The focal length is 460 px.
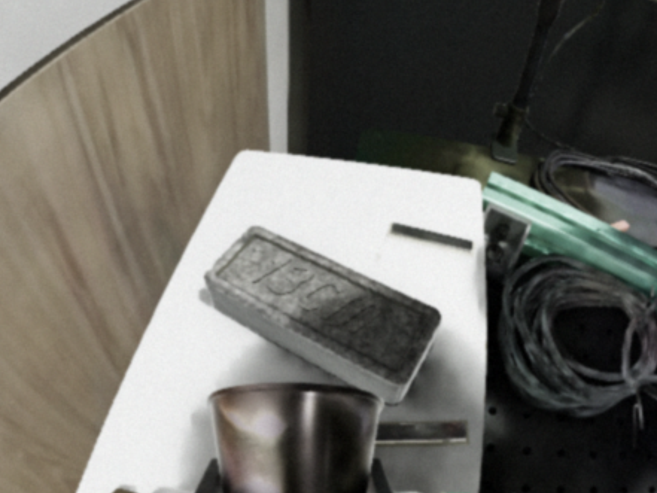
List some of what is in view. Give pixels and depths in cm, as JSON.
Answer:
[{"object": "thin dark strip", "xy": [461, 435], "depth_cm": 21.2}, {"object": "dark grey block", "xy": [358, 322], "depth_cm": 23.0}, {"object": "dark cup", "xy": [270, 437], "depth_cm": 14.5}, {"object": "grey cable coil", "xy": [569, 389], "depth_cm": 25.7}]

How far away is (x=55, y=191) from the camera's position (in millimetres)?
367

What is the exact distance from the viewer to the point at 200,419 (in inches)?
8.72

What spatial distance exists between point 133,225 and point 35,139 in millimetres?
207

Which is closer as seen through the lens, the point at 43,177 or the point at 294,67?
the point at 43,177

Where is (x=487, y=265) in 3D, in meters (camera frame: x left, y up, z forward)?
(-0.123, -0.015, 0.338)

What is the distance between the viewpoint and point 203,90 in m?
0.61

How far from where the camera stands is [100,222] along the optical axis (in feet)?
1.48

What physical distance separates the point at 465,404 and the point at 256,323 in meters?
0.12

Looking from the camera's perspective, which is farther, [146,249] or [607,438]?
[146,249]

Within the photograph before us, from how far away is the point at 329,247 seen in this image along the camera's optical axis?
300 mm

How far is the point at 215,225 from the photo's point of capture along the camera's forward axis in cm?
31.4

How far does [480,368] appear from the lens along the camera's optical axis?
0.790ft

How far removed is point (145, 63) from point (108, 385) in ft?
1.31

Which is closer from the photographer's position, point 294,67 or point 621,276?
point 621,276

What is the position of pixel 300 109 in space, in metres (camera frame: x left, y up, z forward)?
(0.077, 0.379, 1.226)

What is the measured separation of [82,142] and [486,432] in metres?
0.42

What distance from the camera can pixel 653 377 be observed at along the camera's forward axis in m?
0.25
